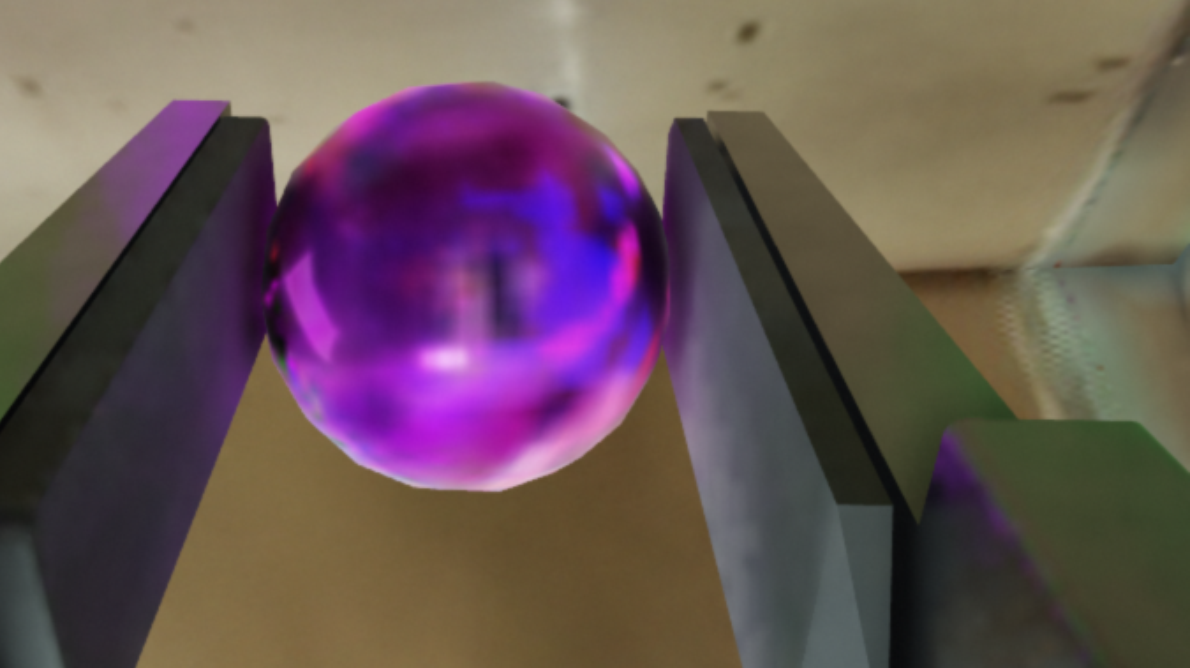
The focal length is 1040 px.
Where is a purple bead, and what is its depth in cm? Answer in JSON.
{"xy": [441, 341], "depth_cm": 6.2}
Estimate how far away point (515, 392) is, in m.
0.064
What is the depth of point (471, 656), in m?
0.360
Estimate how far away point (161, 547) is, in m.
0.051
